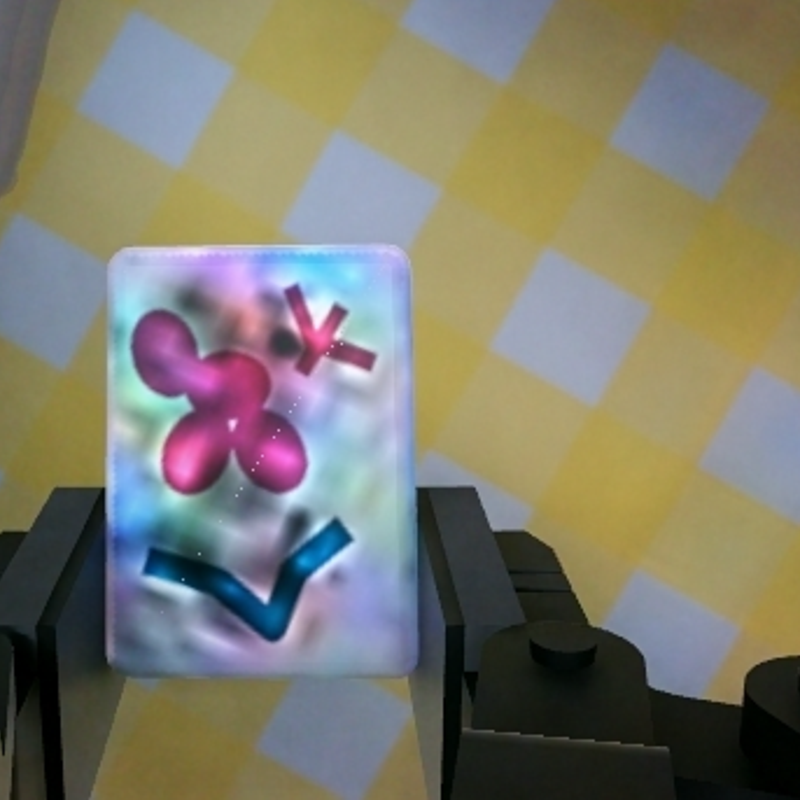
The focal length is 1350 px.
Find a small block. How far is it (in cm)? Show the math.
Location: (204, 423)
Opposite edges: (262, 244), (262, 678)
Span in the image = 678 - 244 = 434 px
Real span ~ 4.2 cm
Distance = focal length * real span / span in the image = 1350 * 4.2 / 434 = 13.1 cm
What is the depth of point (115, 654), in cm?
13.1
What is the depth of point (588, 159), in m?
0.31
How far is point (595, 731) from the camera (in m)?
0.09
